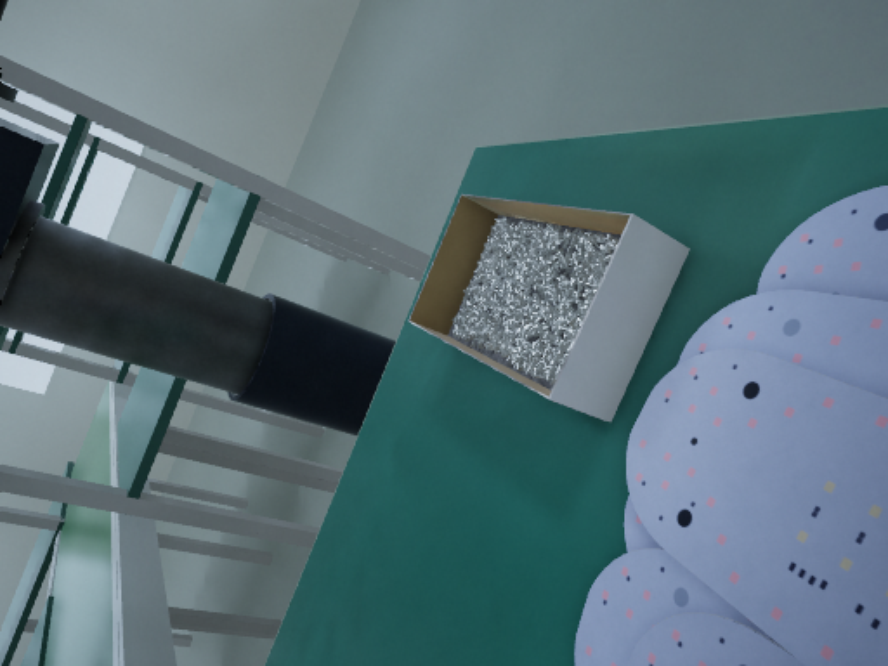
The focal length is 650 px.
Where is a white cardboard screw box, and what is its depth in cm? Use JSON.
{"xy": [583, 384], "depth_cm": 32.2}
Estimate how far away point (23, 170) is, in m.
0.67
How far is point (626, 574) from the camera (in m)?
0.29
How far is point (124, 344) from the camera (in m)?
0.78
